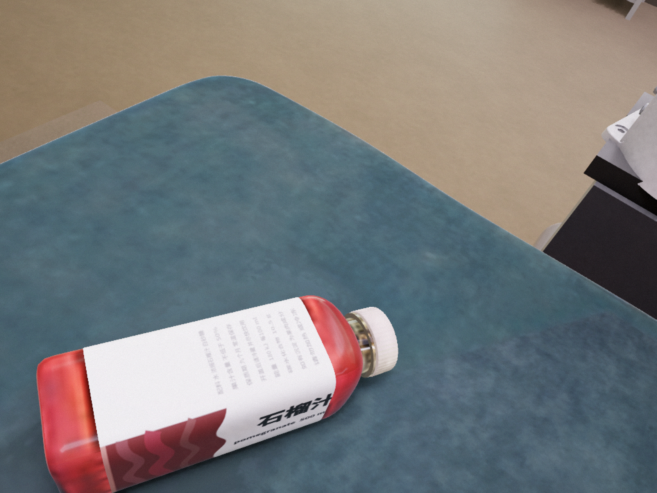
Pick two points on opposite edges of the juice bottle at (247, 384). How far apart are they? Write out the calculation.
Physical span ≈ 16.6 cm
Endpoints: (42, 433), (375, 354)
Span in the image = √((375 - 42)² + (433 - 354)²) = 342 px
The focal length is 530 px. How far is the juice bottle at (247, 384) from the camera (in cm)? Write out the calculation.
Depth = focal length × physical span / span in the image = 530 × 16.6 / 342 = 25.7 cm
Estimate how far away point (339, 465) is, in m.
0.29
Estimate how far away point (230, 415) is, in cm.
24.5
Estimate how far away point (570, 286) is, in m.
0.43
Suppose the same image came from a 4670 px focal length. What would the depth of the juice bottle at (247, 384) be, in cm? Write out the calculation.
Depth = focal length × physical span / span in the image = 4670 × 16.6 / 342 = 226.7 cm
